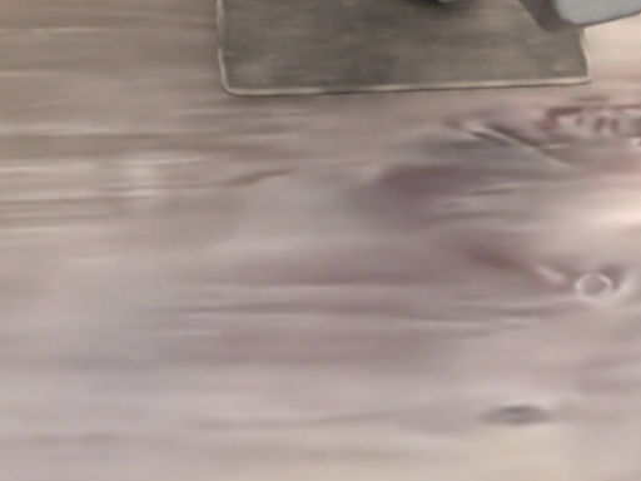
### Not the pixel distance, the real one: how far is point x=446, y=421 from point x=25, y=455? Write numbers in words.
one hundred twelve millimetres

### Between point x=108, y=291 and point x=237, y=306, what's the distance? Write numbers in words.
thirty-seven millimetres

### What distance is there between point x=269, y=138 and point x=358, y=227? Write numbers in words.
forty-six millimetres

### Point x=358, y=227 — depth? Write numbers in words.
eight hundred thirty-eight millimetres

